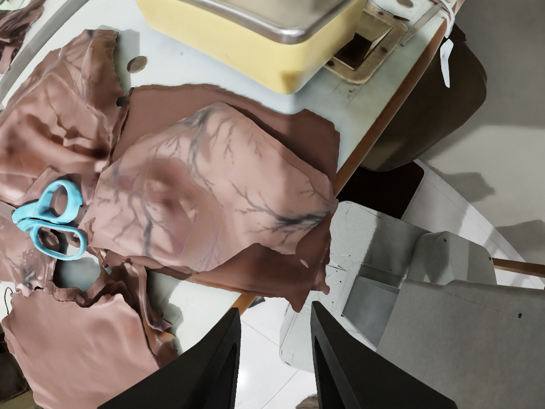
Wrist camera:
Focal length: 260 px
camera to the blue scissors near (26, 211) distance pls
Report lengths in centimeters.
18.2 centimeters or so.
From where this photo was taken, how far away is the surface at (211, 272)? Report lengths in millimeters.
The surface at (211, 272) sits about 192 millimeters away.
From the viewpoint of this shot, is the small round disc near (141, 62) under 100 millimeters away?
no
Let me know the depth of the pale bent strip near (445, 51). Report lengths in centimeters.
Depth: 25.4 centimeters.
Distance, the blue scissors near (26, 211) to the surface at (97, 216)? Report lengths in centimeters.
roughly 9.8 centimeters
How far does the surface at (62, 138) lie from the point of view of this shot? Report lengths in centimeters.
The surface at (62, 138) sits about 18.7 centimeters away.
